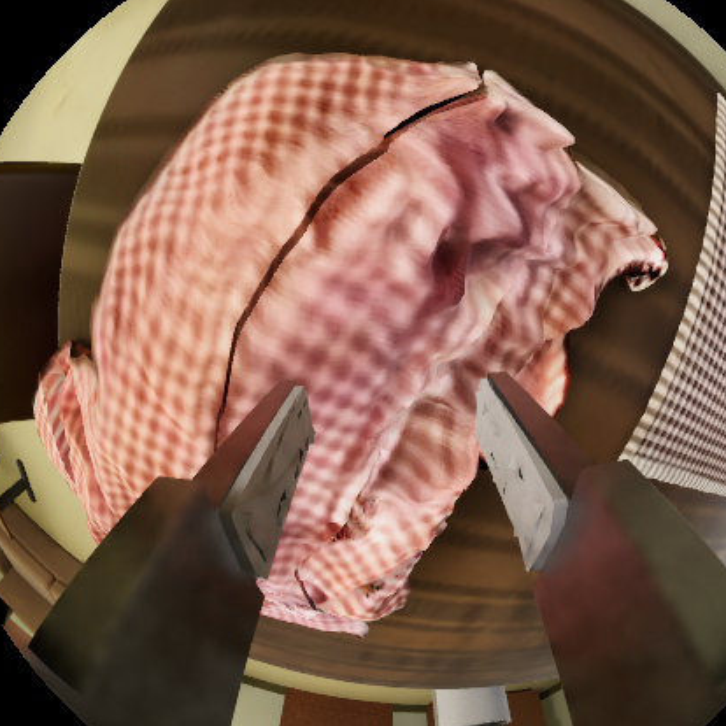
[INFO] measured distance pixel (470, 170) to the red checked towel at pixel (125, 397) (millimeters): 151
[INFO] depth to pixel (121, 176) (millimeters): 127
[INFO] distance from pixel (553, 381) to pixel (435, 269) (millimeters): 89
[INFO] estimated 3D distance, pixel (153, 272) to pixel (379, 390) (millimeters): 98
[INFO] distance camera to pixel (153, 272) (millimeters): 102
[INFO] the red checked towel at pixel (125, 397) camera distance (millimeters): 103
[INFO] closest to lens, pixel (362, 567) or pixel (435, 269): pixel (435, 269)
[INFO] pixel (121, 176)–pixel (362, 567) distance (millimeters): 252
